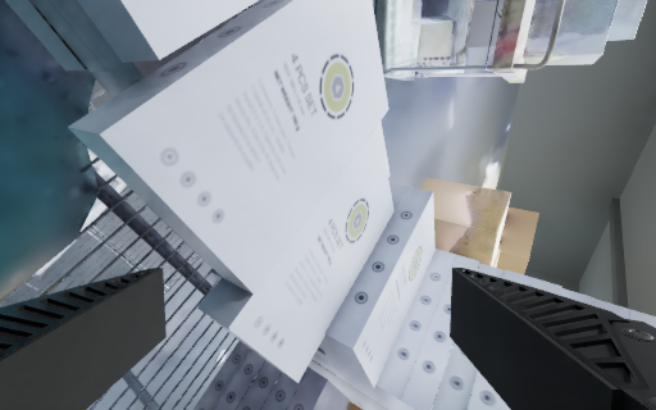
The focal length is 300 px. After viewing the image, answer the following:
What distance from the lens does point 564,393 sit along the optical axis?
2.37 inches

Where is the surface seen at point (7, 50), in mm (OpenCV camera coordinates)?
(-204, -98, 193)

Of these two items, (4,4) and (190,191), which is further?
(4,4)

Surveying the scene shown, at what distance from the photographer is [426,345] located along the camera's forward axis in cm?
33.9

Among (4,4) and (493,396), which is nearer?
(4,4)

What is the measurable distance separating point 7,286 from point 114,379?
8.34 inches

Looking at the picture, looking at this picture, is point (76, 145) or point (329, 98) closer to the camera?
point (329, 98)

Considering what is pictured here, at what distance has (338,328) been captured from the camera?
10.28 inches

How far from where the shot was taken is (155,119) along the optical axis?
11.1 cm

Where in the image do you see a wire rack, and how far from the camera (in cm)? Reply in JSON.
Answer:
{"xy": [156, 240], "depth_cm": 30.5}

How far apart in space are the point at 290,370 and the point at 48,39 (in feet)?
0.821

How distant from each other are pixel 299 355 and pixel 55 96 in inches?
10.22

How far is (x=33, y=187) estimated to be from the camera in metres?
0.218

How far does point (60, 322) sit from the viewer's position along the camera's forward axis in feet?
0.238

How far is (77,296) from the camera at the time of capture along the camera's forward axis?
0.089 meters

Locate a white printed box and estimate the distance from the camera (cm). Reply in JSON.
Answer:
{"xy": [392, 277], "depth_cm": 29.0}

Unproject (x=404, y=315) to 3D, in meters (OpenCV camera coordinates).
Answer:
(0.090, 0.131, 0.359)

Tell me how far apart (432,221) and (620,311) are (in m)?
0.206

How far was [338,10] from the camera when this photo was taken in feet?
0.600
